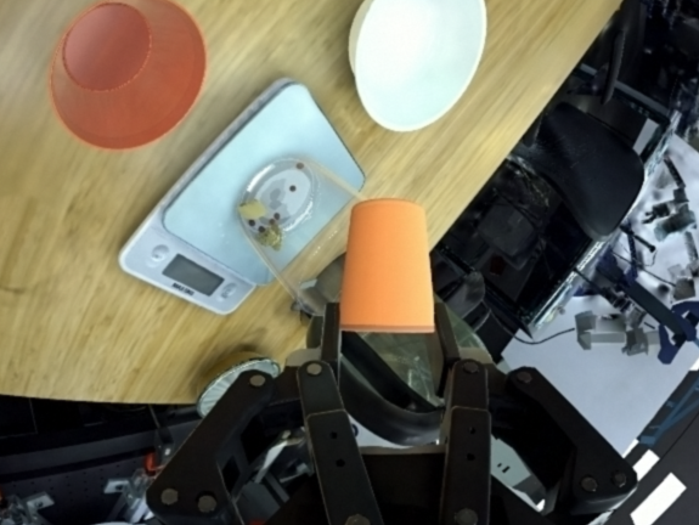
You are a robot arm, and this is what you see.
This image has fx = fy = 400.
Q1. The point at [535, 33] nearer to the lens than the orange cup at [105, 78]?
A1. no

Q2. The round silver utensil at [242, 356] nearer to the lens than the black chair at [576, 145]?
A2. yes

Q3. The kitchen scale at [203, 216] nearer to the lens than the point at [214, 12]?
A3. no

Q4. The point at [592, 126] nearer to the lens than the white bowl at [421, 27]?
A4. no

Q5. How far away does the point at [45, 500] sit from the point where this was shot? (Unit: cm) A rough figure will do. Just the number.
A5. 36

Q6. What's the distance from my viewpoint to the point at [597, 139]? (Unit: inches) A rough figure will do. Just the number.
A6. 42

